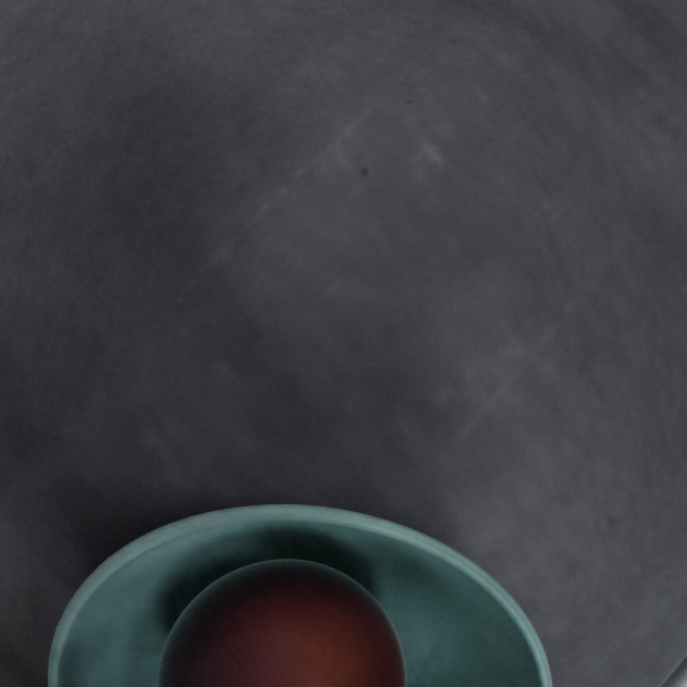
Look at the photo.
Work out which of the dark red fruit @ x=276, y=669 and the point at x=64, y=416 is closer to the camera.
The dark red fruit @ x=276, y=669.
Calculate the distance from the dark red fruit @ x=276, y=669 to the point at x=201, y=199. (in centimeters) Round it. Spell it out.
Fourteen centimetres.
Work out whether the point at x=661, y=629 or the point at x=670, y=167 is the more distant one.
The point at x=670, y=167.
Range to the point at x=275, y=21? (in centimeters) Round it. Spell it out.
Seventeen centimetres.
What's the camera depth reading for the point at x=424, y=646? (in centimeters) Round it. Spell it out.
Thirteen centimetres.
Compute the norm of the vector from the point at x=670, y=167 to the point at x=424, y=646. (in centimeters) Round it. Spell it out.
Twenty-one centimetres.
How long would a straight line from the point at x=275, y=21 to the point at x=203, y=65 be? (in centimeters) Round it. Spell it out.
Four centimetres.
So how far away from us is the point at x=203, y=65 in this picture? (in centimeters) Round it. Spell it out.
Sixteen centimetres.
